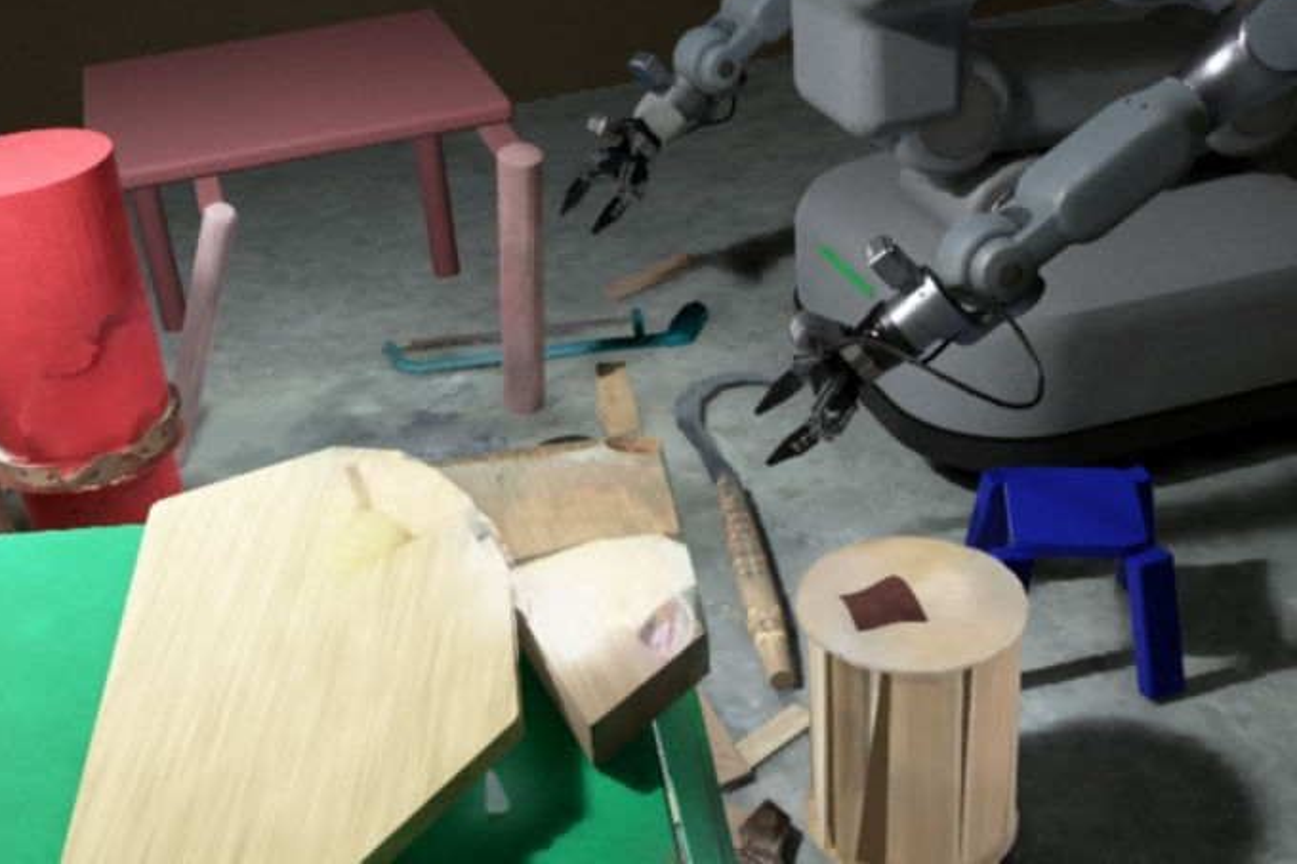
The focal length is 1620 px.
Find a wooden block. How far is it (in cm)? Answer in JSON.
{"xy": [611, 584], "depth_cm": 94.8}
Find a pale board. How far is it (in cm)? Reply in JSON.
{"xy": [250, 697], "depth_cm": 88.8}
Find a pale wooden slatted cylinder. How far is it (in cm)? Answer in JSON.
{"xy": [895, 796], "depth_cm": 139.3}
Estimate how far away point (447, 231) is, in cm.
265.1
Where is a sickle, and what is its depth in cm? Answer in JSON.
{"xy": [737, 533], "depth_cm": 188.2}
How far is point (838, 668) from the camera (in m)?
1.352
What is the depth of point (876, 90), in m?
1.812
